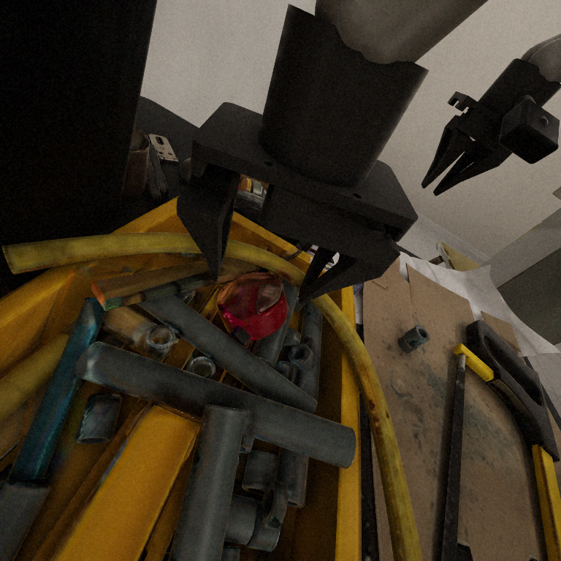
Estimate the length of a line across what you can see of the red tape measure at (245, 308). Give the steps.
Physical span ≈ 5.0 cm
Edges: (222, 319), (284, 292)
Apparent span = √((284 - 222)² + (319 - 292)²) = 68 px
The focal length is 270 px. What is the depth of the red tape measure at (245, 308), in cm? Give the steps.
Distance from the camera = focal length · physical span / apparent span = 270 · 5.0 / 68 = 19.9 cm
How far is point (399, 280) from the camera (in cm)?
37.8
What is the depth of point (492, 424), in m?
0.291
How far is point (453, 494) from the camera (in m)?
0.209
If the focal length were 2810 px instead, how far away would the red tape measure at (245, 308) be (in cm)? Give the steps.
Distance from the camera = focal length · physical span / apparent span = 2810 · 5.0 / 68 = 206.6 cm
